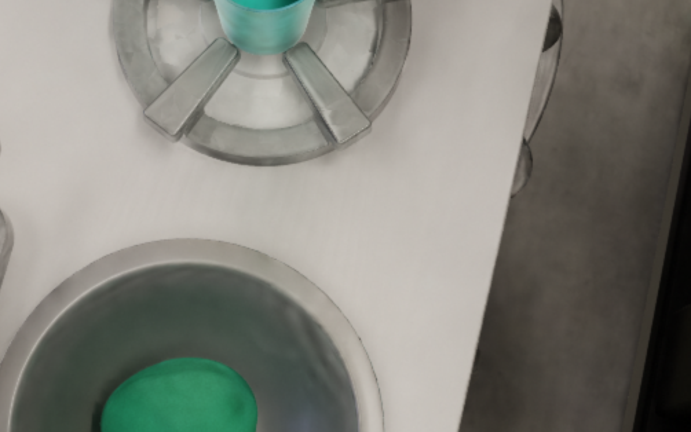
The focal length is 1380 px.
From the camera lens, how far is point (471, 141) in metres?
0.61

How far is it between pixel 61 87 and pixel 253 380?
15.9 cm

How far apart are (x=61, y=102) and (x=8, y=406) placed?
0.13 meters

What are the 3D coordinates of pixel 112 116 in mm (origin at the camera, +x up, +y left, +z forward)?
(44, 102, 605)

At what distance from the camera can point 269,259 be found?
0.59 metres

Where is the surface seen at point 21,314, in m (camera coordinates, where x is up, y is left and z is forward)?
(-0.042, 0.137, 0.584)

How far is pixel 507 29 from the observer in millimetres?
625

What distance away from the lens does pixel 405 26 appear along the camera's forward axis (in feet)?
2.00

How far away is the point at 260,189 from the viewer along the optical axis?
0.60m

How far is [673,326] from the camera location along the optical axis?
101.2cm

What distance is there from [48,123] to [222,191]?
0.267 feet

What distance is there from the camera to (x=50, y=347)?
1.939 feet

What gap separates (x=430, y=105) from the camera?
0.61m

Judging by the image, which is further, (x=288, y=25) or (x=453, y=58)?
(x=453, y=58)

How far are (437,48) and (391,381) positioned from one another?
0.15 metres

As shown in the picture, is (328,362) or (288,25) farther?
(328,362)

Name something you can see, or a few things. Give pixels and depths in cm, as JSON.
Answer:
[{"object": "green ball", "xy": [207, 409], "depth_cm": 58.3}]
